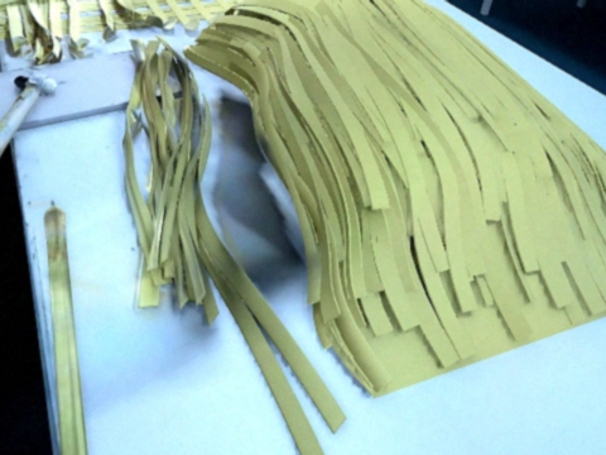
Given point column 357, row 32 and the long yellow strip at column 67, row 425, return the one closer to the camera.
long yellow strip at column 67, row 425
Given point column 349, row 70 and the palm leaf strip at column 308, row 441, return the one closer to the camera.
palm leaf strip at column 308, row 441
Given point column 120, row 333 and point column 309, row 221, return the one closer to the camera.
point column 120, row 333
Given point column 197, row 63 and point column 587, row 168, return the one closer to the camera.
point column 587, row 168
How far does point column 201, row 250 lie from the point of view of this shot? [centimeters] A rough figure will do. Leave out the unit.
76
